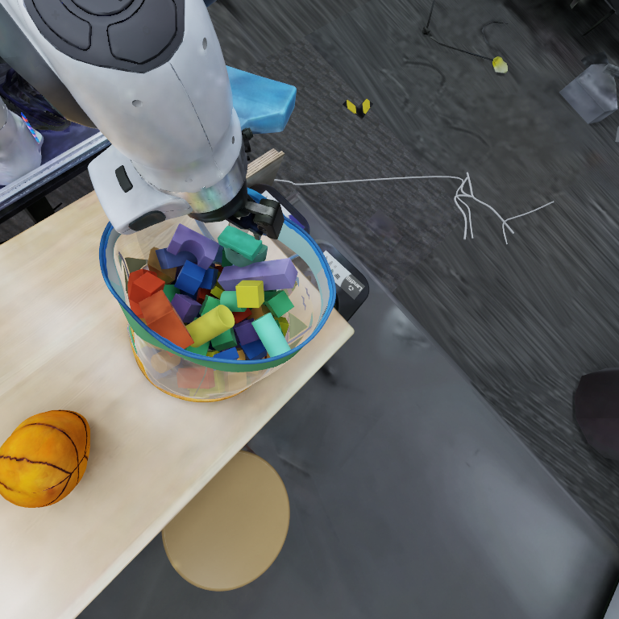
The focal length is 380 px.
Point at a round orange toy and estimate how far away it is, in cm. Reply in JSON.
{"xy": [51, 462], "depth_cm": 53.9}
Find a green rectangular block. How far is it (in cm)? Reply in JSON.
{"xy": [237, 244], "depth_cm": 61.3}
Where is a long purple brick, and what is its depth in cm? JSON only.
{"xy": [282, 271], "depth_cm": 59.5}
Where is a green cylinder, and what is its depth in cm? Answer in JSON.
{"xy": [262, 325], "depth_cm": 60.8}
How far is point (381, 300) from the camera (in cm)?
202.4
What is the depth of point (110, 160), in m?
0.307
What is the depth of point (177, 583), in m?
1.470
